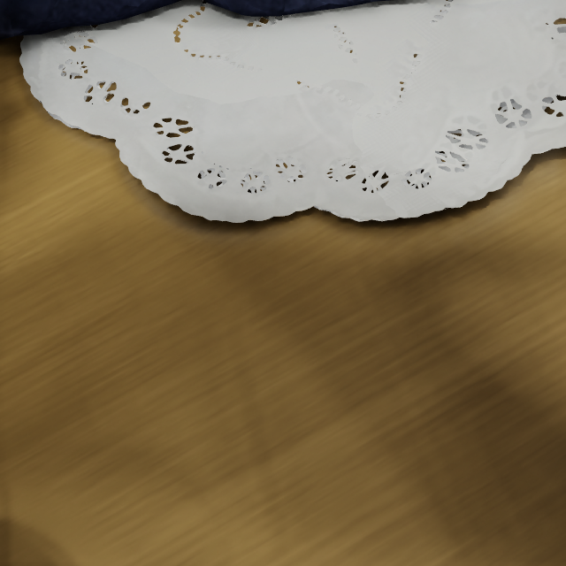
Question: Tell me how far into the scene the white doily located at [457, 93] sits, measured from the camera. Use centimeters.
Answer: about 65.3 cm

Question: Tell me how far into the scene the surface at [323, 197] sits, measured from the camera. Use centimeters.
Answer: about 62.2 cm

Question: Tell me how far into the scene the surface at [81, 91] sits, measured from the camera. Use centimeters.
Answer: about 65.9 cm

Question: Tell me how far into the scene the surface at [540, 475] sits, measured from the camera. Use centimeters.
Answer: about 55.2 cm

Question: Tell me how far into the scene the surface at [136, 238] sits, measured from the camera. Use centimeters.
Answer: about 61.8 cm

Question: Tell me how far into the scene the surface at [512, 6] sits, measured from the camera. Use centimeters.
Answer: about 68.3 cm

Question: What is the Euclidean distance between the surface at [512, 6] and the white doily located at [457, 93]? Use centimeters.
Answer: about 5.6 cm

